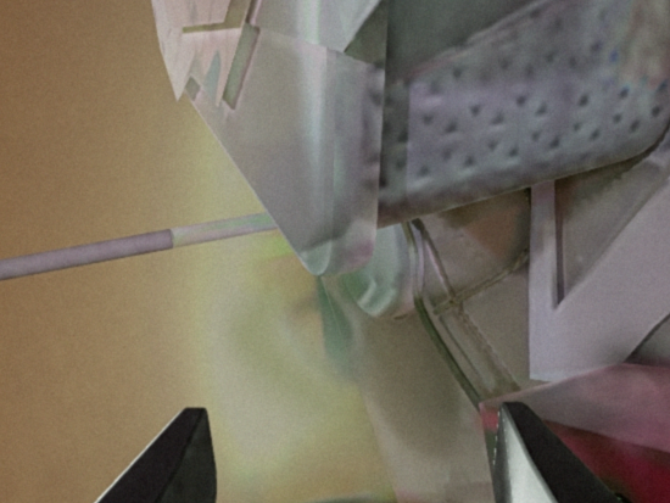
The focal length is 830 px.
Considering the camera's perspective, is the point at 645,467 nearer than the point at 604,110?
Yes

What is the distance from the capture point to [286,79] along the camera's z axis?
20.2 cm

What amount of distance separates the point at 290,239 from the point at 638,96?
100 mm

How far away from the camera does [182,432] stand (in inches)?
3.84

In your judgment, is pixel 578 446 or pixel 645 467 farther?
pixel 578 446

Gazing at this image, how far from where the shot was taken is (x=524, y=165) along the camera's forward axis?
216 millimetres

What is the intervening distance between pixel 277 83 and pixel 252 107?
27 mm

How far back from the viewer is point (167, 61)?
31.1cm

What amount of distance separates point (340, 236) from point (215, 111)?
0.102 metres

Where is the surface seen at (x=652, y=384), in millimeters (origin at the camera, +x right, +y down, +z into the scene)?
(88, 37, 230)

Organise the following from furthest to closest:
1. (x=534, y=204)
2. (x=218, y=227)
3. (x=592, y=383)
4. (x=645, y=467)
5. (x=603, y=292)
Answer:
(x=218, y=227) > (x=534, y=204) > (x=603, y=292) > (x=592, y=383) > (x=645, y=467)

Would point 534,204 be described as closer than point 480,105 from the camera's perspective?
No

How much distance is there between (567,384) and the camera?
0.801 ft

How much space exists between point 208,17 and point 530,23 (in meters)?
0.084

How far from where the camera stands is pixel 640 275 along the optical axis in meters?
0.251

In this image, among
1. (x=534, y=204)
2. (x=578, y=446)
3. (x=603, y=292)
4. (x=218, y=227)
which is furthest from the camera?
(x=218, y=227)

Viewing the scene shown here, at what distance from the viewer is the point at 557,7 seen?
0.638 feet

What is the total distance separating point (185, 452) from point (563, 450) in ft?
0.136

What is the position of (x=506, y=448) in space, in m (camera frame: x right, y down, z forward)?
(0.021, 0.024, 0.102)

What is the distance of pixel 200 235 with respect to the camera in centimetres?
36.7

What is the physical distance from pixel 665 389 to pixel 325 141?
11.5 centimetres

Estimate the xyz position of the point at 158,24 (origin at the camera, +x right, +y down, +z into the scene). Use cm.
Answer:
(-6.7, -8.6, 31.3)

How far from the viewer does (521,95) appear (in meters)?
0.203
